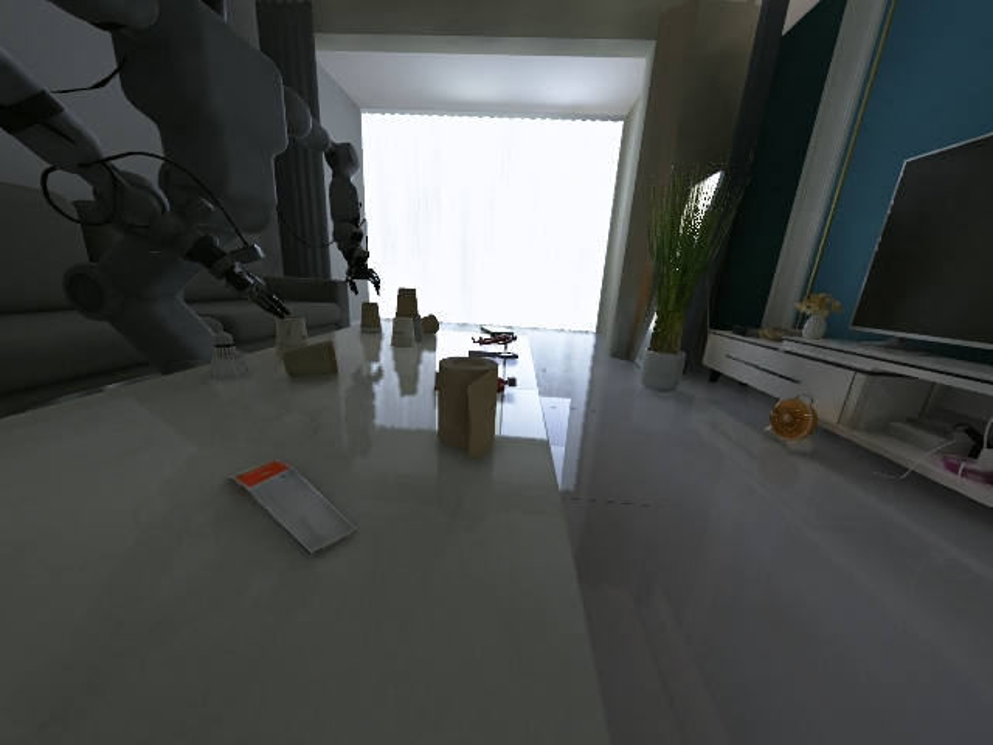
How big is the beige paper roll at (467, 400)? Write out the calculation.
Real size ≈ 11.8 cm
Opposite edges: (467, 356), (467, 449)
Size in pixels = 449 - 356 = 93 px
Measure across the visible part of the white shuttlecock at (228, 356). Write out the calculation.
Real size ≈ 8.0 cm
Opposite edges: (228, 334), (228, 377)
Size in pixels = 377 - 334 = 43 px
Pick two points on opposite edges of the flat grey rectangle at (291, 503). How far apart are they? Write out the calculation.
Real size ≈ 4.6 cm
Opposite edges: (276, 521), (310, 483)
Size in pixels = √((310 - 276)² + (521 - 483)²) = 51 px
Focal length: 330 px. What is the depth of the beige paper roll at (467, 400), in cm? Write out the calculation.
Depth = focal length · real size / size in pixels = 330 · 11.8 / 93 = 41.9 cm
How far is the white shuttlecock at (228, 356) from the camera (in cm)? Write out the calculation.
Depth = focal length · real size / size in pixels = 330 · 8.0 / 43 = 61.4 cm
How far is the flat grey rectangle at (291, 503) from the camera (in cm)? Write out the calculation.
Depth = focal length · real size / size in pixels = 330 · 4.6 / 51 = 29.8 cm
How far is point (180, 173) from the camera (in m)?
0.78
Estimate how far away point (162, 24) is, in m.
0.65
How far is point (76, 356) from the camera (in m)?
0.99
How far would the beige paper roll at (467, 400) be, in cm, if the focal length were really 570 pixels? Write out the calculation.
Depth = focal length · real size / size in pixels = 570 · 11.8 / 93 = 72.3 cm
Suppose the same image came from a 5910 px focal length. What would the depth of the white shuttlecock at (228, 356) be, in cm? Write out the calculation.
Depth = focal length · real size / size in pixels = 5910 · 8.0 / 43 = 1099.5 cm
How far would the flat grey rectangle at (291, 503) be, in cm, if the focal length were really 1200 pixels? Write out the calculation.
Depth = focal length · real size / size in pixels = 1200 · 4.6 / 51 = 108.2 cm
